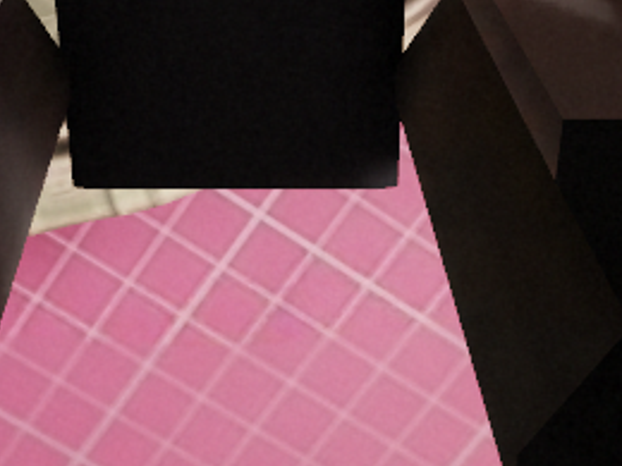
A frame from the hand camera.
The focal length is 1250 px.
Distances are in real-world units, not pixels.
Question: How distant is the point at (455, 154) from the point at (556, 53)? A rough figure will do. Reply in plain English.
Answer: It comes to 1 inch.

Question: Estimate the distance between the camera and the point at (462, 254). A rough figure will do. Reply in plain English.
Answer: The camera is 3 inches from the point at (462, 254).

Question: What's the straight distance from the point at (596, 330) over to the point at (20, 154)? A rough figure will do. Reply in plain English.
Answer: The distance is about 2 inches.

